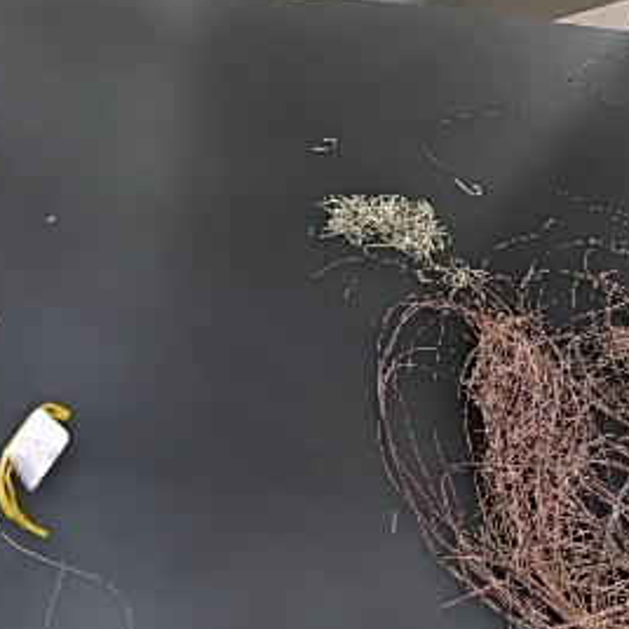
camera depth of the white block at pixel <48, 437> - 190 millimeters
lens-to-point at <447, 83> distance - 409 millimeters
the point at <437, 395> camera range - 275 millimeters
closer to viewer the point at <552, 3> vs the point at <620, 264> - The point at <620, 264>
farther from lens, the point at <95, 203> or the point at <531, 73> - The point at <531, 73>
